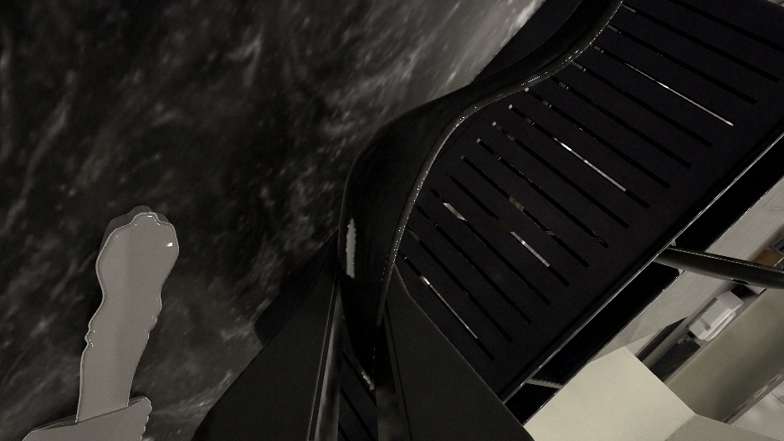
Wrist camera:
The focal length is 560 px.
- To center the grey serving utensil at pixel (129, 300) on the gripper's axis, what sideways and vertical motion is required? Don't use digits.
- Left by eighty-four millimetres; down by thirty-nine millimetres.
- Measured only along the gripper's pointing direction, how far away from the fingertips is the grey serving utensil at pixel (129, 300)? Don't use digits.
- Thirty-two millimetres.
